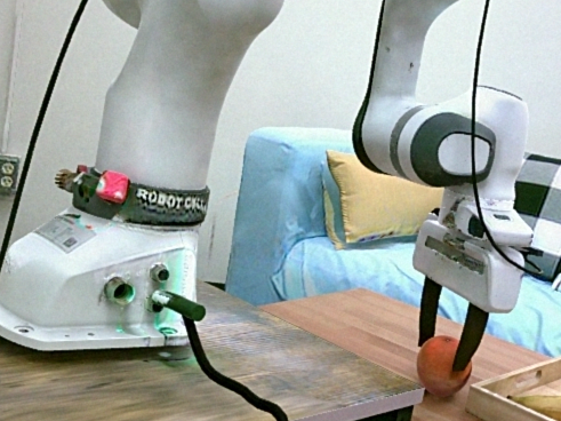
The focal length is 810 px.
Can you tell me whether the surface at (34, 357) or the surface at (403, 261) is closer to the camera?
surface at (34, 357)

Let me know the depth of the surface at (358, 261). Answer in meters. Digits only.
1.85

When you look at this picture and think about how far things are from the camera, which would you say is nearer, the surface at (555, 406) or the surface at (81, 42)?
surface at (555, 406)

How far away from the viewer does the surface at (317, 241) sit, in meters? Digits only.
1.95

